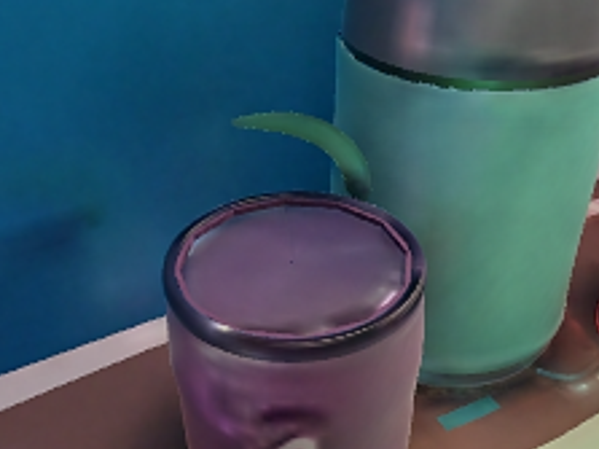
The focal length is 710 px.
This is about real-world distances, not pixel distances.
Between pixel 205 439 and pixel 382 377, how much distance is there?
0.054m

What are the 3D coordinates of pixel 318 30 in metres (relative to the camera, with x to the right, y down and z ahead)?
(0.007, -0.069, 0.272)

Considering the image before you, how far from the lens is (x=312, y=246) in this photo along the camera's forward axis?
0.638ft

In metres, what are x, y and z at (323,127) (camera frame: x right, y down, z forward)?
(0.007, -0.026, 0.204)

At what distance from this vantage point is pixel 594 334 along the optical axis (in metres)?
0.283

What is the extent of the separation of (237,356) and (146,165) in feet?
0.386

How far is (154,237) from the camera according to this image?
0.276 m

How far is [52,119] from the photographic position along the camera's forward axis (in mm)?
235

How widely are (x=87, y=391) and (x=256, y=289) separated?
0.381ft

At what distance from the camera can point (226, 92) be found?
26.4cm

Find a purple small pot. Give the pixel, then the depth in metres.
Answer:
(315, 423), 0.170 metres

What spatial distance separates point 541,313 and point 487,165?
68 millimetres

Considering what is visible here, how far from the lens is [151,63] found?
244mm

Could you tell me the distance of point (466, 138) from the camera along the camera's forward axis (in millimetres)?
204

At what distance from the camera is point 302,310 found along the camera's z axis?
172 mm
